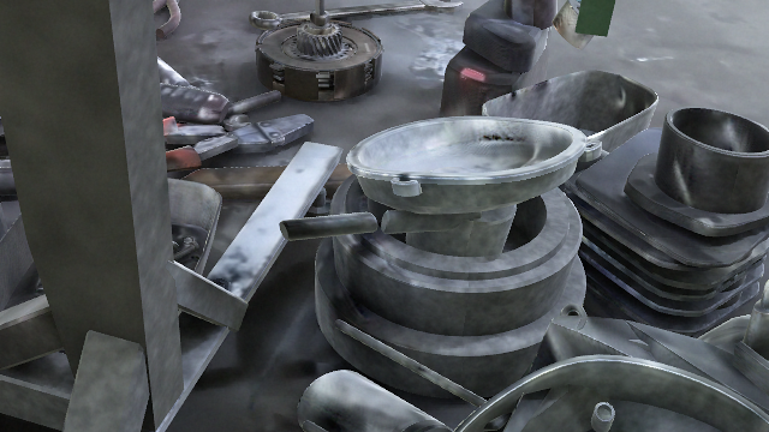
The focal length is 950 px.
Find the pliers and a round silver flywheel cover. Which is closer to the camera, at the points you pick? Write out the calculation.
Pliers: at (300, 125), depth ≈ 84.2 cm
Round silver flywheel cover: at (383, 157), depth ≈ 63.8 cm
Depths: 63.8 < 84.2
Answer: round silver flywheel cover
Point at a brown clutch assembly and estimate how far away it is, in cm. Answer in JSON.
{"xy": [305, 90], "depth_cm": 90.0}
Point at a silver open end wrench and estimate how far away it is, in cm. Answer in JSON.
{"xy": [340, 12], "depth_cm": 107.8}
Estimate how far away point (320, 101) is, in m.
0.907
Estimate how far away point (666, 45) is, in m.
1.070
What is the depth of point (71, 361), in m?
0.479
